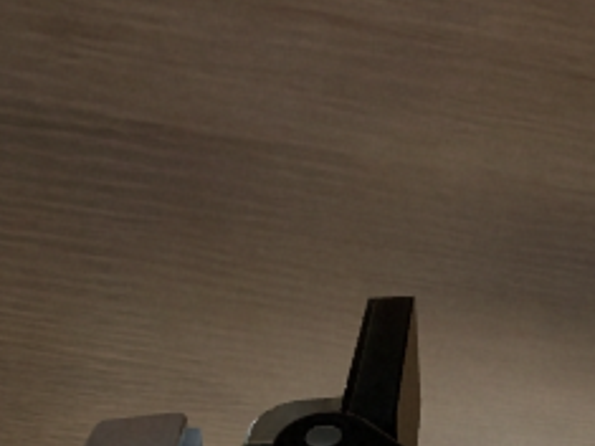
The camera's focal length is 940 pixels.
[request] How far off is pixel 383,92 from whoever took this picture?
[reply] 24.5 centimetres
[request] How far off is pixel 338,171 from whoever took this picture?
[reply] 25.7 centimetres
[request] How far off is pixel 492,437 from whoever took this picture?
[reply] 28.9 centimetres
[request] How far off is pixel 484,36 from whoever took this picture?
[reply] 23.3 centimetres
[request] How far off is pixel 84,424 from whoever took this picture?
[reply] 31.2 centimetres
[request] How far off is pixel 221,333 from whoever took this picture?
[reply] 28.8 centimetres
